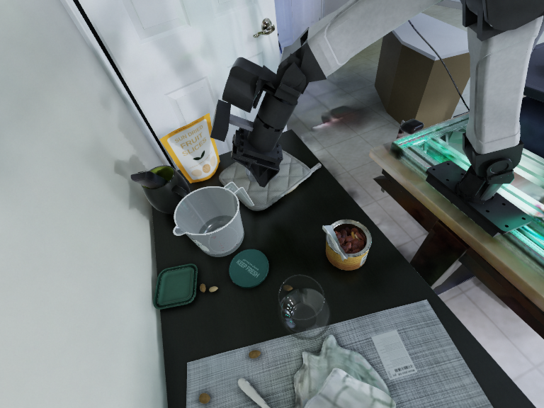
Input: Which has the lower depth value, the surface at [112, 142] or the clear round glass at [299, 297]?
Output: The clear round glass at [299, 297].
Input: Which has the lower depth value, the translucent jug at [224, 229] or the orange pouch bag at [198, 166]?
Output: The translucent jug.
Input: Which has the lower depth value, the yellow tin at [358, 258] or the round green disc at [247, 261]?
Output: The yellow tin.
